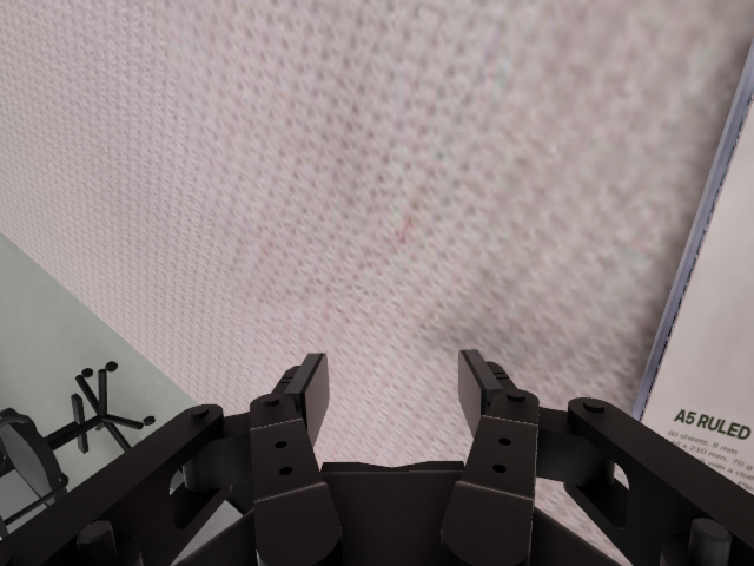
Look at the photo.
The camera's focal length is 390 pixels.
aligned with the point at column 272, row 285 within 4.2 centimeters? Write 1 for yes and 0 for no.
0
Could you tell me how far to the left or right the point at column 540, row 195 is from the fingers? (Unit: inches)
About 2.1 inches to the right.
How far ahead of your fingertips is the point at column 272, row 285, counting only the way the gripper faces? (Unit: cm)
8.5 centimeters along the approach axis.
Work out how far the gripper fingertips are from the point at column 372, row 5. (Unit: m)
Roughly 0.146 meters.
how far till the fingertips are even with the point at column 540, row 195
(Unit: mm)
It's 9 millimeters.
